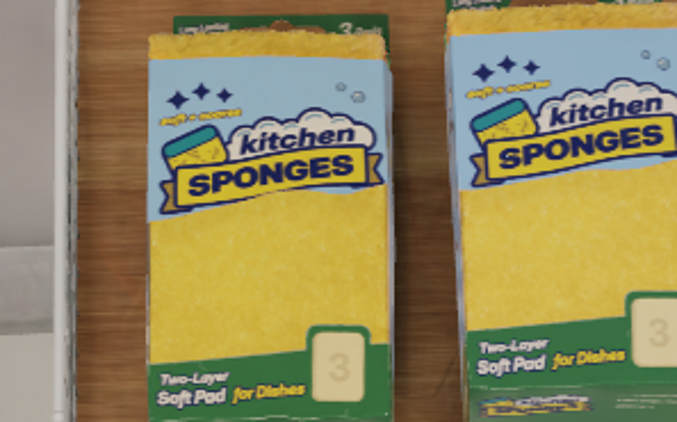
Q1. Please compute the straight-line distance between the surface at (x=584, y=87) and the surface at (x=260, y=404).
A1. ~136 millimetres

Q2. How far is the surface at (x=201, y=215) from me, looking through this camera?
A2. ~1076 millimetres

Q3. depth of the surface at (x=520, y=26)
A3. ~1099 millimetres

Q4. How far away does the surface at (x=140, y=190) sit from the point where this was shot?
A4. ~1150 millimetres

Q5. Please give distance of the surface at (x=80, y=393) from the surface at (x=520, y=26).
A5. ~172 millimetres

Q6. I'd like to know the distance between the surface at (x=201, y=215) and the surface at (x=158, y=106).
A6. ~37 millimetres

